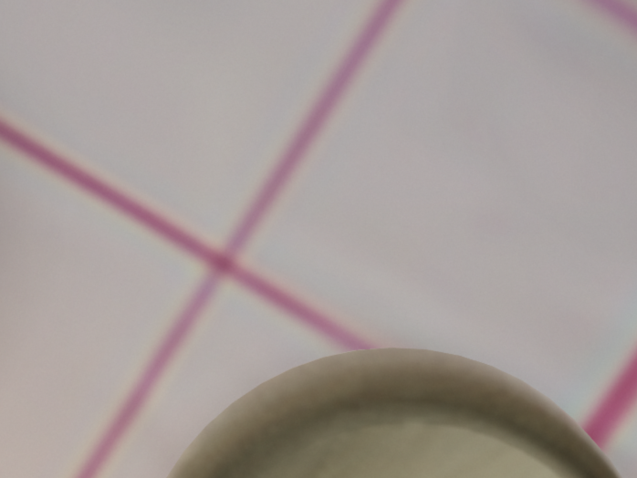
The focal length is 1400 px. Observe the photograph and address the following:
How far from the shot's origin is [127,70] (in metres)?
0.17

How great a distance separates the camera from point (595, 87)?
0.551 ft

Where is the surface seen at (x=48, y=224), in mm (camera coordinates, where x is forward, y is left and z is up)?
(171, 33, 2)

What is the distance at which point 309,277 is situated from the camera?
172mm

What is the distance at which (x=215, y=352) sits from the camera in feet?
0.57

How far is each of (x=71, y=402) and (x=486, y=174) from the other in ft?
0.19

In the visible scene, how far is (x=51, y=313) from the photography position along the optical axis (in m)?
0.17

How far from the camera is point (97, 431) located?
17.5 cm

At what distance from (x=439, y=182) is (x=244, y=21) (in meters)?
0.03

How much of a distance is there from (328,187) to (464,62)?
22 mm

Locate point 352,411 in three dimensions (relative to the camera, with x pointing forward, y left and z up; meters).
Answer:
(0.113, -0.003, -0.014)

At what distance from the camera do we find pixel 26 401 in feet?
0.57

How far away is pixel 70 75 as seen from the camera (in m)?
0.17

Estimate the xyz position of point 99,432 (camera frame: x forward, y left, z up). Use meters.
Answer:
(0.175, 0.027, -0.024)

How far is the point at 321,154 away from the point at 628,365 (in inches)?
1.81

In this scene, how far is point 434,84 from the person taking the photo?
168mm

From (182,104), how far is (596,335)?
0.190ft

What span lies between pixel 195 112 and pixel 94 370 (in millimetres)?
35
